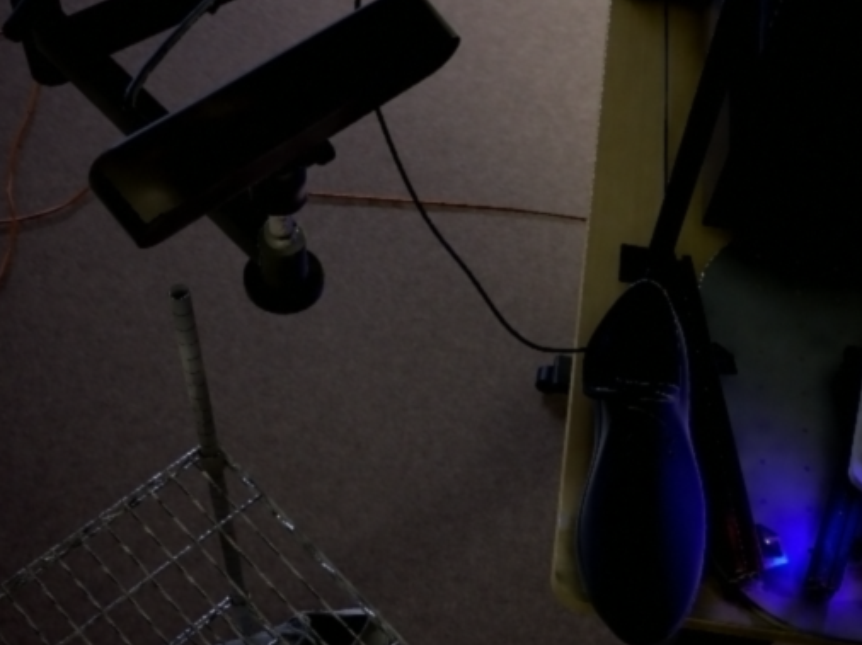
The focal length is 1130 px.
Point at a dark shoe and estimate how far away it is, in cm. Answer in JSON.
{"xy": [646, 419], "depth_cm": 91.9}
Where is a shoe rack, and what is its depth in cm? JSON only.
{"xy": [215, 455], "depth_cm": 134.8}
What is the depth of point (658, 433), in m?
0.918
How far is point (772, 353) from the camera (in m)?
1.084
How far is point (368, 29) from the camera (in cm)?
48.6
